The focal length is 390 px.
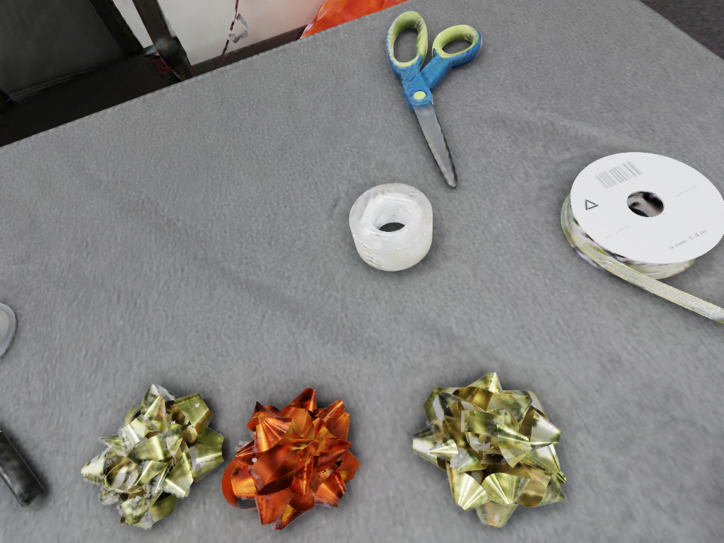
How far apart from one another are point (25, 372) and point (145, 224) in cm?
13.0

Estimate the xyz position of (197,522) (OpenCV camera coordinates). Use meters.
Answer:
(-0.088, 0.134, 0.210)

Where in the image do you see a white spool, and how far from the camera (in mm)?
[681, 201], 232 mm

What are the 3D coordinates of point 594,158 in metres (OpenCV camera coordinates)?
(0.167, -0.082, 0.282)

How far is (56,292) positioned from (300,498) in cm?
24.0

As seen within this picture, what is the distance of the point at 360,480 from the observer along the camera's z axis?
0.208 m

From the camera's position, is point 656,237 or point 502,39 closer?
point 656,237

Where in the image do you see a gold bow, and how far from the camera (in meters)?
(150, 466), 0.199 meters

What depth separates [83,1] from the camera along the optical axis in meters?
0.852

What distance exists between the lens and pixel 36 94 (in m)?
0.942

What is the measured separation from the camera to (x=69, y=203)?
1.120 ft

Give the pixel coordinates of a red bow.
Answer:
[270, 461]

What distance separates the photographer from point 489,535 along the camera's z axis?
18.8cm

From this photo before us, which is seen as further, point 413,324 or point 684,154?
point 684,154

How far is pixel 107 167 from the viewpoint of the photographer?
0.353 m

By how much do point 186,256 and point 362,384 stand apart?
167 millimetres

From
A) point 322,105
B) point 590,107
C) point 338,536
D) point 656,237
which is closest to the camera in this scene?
point 338,536

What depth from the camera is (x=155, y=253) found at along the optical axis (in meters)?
0.301

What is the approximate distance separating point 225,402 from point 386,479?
0.346 ft

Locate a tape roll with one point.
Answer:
(389, 247)

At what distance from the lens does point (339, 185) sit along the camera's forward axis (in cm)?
30.6
